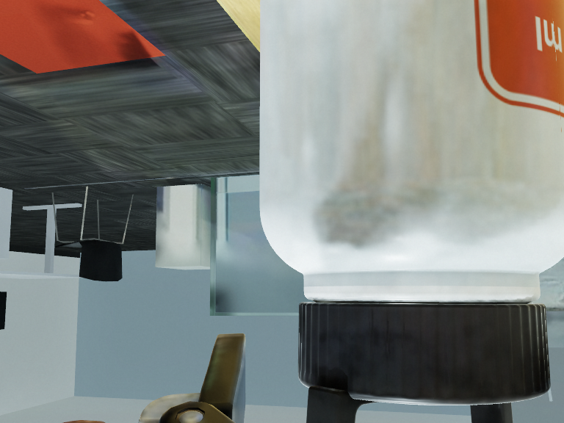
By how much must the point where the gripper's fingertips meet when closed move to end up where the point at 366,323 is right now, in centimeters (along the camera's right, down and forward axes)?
(-1.3, -1.2, -2.8)

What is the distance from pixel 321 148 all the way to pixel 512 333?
6.3 centimetres

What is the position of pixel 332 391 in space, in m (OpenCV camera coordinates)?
(0.012, 0.043, 0.141)

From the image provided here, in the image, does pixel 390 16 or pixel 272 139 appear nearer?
pixel 390 16

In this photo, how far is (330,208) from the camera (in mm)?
135

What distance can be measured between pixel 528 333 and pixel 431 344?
26 millimetres

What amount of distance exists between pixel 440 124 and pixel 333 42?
3.3 centimetres

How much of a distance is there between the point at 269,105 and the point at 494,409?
116mm

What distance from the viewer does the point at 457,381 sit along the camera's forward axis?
0.436 ft

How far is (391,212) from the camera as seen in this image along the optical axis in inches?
5.05

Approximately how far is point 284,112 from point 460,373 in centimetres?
7.6

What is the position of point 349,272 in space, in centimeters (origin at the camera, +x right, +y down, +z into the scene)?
(1.7, 1.5, 14.3)

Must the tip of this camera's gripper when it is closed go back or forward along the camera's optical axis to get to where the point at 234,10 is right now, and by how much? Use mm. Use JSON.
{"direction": "forward", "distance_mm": 279}

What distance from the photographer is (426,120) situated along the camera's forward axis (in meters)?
0.128

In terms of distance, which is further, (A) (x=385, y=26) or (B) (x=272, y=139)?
(B) (x=272, y=139)

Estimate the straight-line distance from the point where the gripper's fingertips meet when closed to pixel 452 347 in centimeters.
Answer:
3.5

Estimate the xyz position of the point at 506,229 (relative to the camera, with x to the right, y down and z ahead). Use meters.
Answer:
(0.049, 0.004, 0.129)

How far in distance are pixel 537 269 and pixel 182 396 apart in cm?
9.2

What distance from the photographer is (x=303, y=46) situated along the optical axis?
0.477ft

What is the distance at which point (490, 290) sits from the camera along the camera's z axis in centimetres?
13.6

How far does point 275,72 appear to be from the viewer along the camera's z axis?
0.510ft

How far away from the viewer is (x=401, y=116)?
0.425 feet

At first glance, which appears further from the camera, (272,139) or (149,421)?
(272,139)

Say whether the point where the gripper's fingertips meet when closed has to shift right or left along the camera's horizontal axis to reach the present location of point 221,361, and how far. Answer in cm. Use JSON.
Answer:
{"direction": "left", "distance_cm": 4.7}

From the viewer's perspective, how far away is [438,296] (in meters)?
0.135
